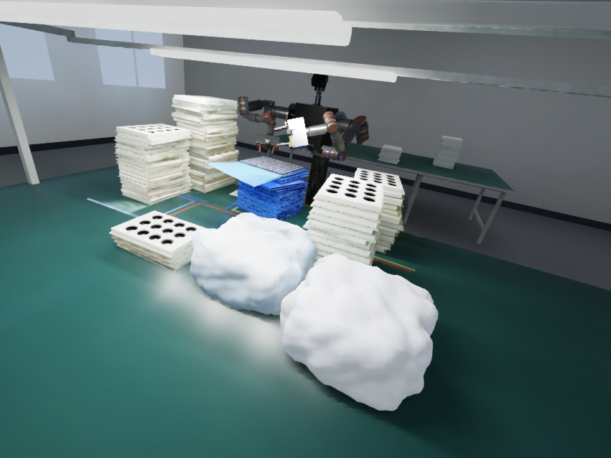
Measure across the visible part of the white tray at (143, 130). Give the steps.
Actual size: about 35.6 cm
Edge pixels: (125, 133), (188, 129)
Size in pixels = sqrt((188 - 125)^2 + (133 - 129)^2) = 63 px
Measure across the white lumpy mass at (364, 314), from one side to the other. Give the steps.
Actual size: about 35.7 cm
Edge pixels: (334, 387), (383, 270)
Size in pixels = sqrt((383 - 334)^2 + (387 - 270)^2) = 127 px
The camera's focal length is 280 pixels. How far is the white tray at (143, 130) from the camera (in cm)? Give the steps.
Depth = focal length * actual size / size in pixels = 280 * 35.6 / 63 = 158.2 cm
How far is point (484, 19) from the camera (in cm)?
32.3
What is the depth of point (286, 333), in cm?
74.7
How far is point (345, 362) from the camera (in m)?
0.664
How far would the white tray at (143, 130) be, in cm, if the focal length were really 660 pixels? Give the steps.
Depth = focal length * actual size / size in pixels = 660 * 35.6 / 63 = 373.0 cm
